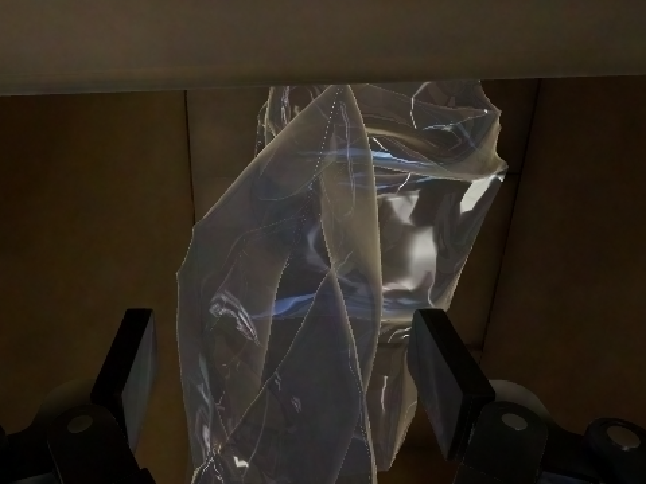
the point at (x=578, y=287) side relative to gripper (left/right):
right
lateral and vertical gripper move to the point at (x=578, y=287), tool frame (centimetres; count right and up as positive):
[14.1, -3.8]
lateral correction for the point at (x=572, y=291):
right
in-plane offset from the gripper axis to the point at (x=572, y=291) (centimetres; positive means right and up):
[14.2, -4.2]
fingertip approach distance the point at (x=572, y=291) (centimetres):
7.9
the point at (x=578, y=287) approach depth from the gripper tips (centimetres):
7.6
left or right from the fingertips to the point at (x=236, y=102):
left
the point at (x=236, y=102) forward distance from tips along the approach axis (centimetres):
18.1
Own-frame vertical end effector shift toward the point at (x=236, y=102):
up
